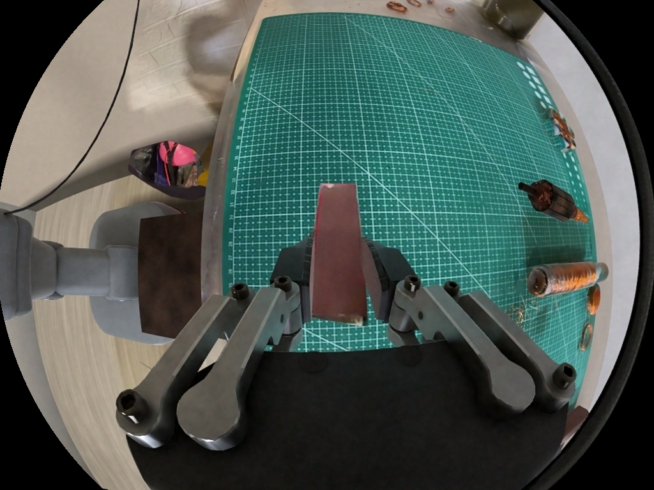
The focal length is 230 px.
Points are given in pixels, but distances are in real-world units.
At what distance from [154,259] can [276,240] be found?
53.3 cm

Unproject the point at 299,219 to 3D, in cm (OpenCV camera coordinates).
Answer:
(-1.9, -1.8, 15.7)

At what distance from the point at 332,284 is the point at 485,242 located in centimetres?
13.3

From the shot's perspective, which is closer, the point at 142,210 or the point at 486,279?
the point at 486,279

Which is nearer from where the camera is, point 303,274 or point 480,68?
point 303,274

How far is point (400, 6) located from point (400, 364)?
416 mm

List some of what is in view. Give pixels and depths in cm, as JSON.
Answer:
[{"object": "copper-wound tube", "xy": [578, 272], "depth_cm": 12.5}, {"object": "rotor", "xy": [543, 203], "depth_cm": 13.9}, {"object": "flower-shaped tube ring", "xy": [550, 117], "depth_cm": 16.3}]

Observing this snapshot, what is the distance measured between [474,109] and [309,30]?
20.6 centimetres

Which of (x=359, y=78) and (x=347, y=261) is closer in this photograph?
(x=347, y=261)

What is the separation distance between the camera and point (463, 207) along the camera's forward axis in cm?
16.0

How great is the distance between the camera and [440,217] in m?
0.16

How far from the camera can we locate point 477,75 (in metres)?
0.18

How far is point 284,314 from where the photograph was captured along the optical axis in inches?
2.36

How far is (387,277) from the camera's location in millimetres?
79

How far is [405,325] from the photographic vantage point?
71mm

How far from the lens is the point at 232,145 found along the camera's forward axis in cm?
16.4

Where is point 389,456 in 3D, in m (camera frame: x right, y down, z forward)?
(0.010, 0.033, 0.023)

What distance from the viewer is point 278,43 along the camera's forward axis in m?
0.18
